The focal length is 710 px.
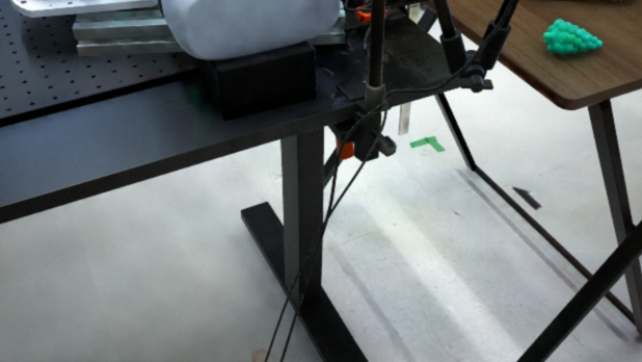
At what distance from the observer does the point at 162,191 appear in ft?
5.851

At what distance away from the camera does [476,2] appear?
102.8 cm

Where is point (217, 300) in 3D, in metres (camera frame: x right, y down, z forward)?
(-0.221, 0.254, 1.519)

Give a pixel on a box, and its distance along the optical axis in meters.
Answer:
(249, 79), 0.781 meters

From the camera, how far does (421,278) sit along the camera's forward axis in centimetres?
156.7

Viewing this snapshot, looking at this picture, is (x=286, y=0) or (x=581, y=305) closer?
(x=286, y=0)

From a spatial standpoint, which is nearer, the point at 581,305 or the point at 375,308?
the point at 581,305

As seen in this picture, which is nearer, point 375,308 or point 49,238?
point 375,308

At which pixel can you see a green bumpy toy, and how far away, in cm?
(559, 35), 89.0 cm

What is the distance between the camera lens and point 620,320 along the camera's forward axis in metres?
1.480

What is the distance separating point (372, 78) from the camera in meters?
0.781

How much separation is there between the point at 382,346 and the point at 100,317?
0.588 meters

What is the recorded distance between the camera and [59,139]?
772 mm

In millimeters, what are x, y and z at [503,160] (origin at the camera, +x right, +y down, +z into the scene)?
(482, -54, 1882)

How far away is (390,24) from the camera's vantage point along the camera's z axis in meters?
0.967

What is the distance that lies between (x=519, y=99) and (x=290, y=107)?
1.436 m

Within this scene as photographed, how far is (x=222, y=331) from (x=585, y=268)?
0.796 metres

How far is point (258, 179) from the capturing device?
182.1 cm

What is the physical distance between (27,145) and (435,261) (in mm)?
1041
